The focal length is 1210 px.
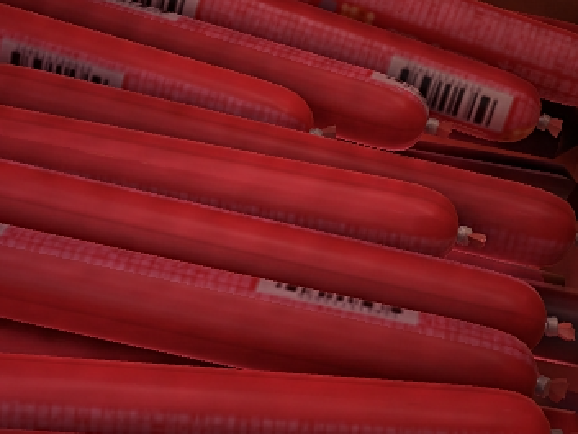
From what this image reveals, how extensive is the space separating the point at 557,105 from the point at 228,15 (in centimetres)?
8.9

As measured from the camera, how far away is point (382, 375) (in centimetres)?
22.1

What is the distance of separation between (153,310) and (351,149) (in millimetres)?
63

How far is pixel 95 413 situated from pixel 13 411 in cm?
1.3

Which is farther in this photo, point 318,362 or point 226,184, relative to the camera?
point 226,184

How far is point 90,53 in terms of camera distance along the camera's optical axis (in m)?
0.280

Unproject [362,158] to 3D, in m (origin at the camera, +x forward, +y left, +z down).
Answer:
(0.260, -0.016, -0.013)

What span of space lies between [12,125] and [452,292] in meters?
0.098

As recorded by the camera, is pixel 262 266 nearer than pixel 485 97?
Yes

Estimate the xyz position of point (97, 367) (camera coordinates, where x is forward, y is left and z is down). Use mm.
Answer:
(207, 33, 26)

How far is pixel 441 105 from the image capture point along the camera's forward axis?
0.956 ft

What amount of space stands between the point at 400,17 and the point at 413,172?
5.4 centimetres

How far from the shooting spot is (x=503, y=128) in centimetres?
29.1

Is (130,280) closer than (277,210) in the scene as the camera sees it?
Yes

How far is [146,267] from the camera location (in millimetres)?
227

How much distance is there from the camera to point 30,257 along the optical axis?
0.226 meters

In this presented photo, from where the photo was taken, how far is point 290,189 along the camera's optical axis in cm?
24.5

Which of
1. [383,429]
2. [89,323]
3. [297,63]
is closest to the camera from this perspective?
[383,429]

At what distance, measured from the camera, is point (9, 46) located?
0.283 meters

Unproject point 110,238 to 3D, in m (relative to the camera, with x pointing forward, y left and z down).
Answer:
(0.238, 0.035, 0.004)

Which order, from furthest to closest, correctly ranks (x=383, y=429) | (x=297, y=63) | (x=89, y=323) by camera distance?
(x=297, y=63) → (x=89, y=323) → (x=383, y=429)

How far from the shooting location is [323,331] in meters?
0.222

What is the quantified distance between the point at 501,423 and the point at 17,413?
83 mm
